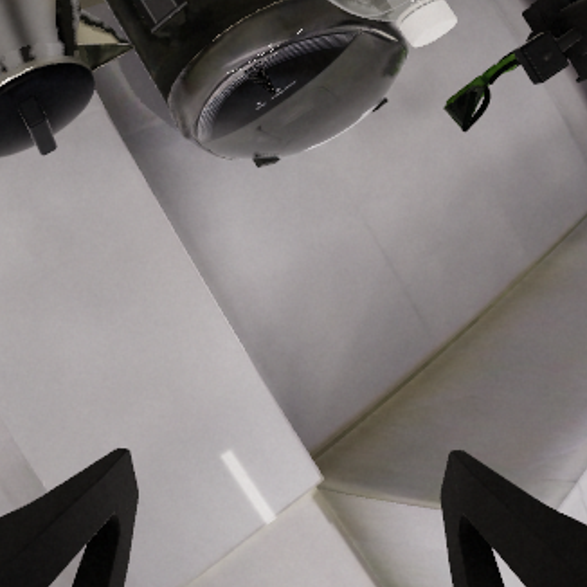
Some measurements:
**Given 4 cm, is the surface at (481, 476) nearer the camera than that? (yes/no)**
no

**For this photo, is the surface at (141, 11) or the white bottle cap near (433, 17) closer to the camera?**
The white bottle cap near (433, 17) is in front.

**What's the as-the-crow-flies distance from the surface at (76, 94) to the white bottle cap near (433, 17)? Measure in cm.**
Around 22.0 cm.

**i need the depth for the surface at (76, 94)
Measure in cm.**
Somewhere near 31.2 cm.

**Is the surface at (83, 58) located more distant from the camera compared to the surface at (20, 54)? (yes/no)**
yes

